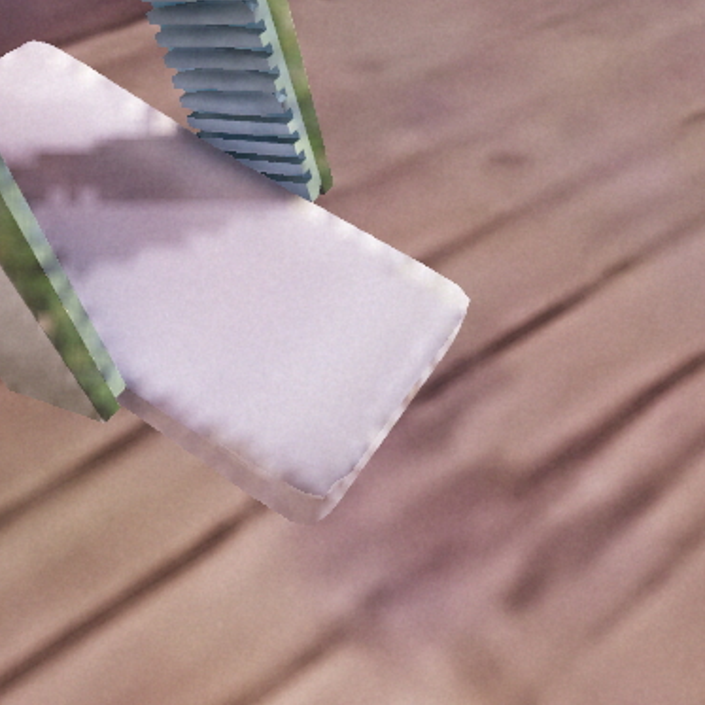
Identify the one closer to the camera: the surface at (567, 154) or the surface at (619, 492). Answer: Looks like the surface at (619, 492).
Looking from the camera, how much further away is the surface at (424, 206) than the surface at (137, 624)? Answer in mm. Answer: by 81 millimetres
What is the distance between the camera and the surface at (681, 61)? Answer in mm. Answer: It's about 327 millimetres away.
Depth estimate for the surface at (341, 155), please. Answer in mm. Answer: Depth: 271 millimetres.
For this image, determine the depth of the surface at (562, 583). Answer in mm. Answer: I'd estimate 206 millimetres.
